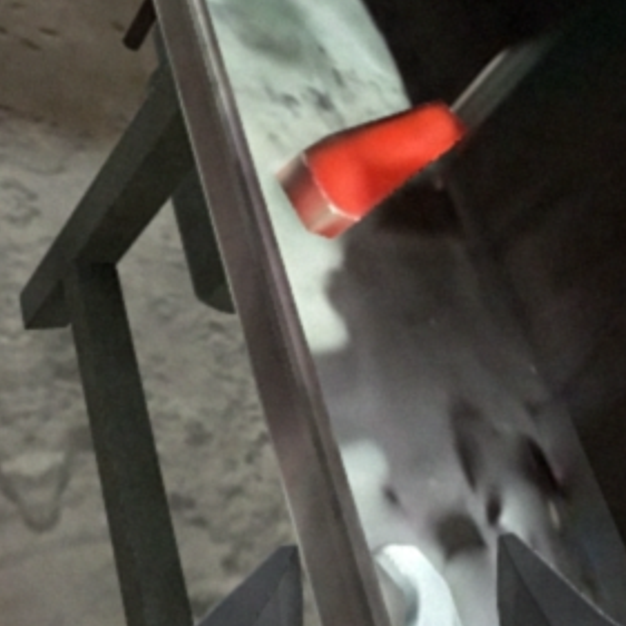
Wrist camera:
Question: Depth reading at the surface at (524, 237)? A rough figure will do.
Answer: 29 cm

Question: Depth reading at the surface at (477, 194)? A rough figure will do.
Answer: 31 cm

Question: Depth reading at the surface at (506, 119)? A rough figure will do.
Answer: 30 cm

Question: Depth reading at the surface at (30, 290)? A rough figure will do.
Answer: 79 cm

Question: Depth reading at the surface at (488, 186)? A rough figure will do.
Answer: 31 cm

